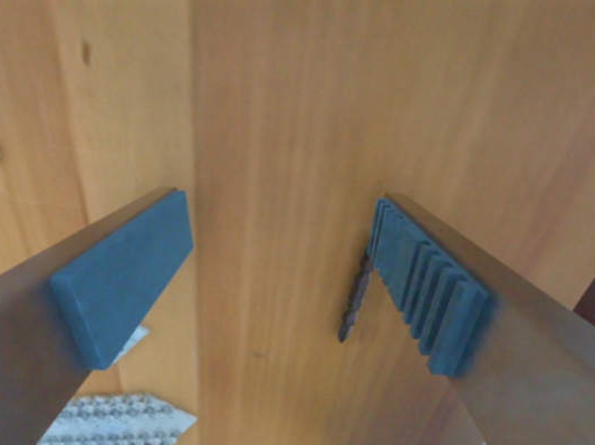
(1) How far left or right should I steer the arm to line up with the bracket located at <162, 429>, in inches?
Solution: left 3.1 inches
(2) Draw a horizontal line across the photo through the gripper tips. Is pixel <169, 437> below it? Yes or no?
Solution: yes
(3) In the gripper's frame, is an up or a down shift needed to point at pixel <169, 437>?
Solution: down
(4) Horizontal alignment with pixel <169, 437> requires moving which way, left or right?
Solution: left
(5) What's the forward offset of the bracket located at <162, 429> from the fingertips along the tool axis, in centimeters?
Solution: 1.5 centimeters
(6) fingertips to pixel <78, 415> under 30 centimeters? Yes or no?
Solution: yes
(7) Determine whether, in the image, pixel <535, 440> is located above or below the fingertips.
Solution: below
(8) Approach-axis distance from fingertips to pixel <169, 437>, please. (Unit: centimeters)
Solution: 1.1 centimeters
